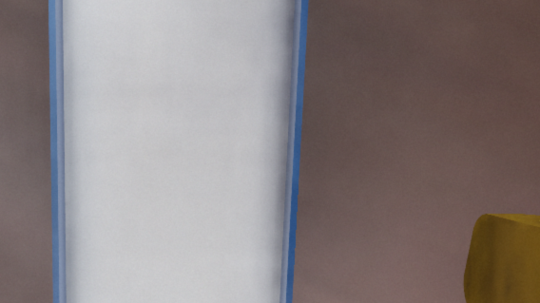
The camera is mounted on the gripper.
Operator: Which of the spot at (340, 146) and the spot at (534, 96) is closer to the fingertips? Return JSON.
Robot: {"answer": "spot at (340, 146)"}
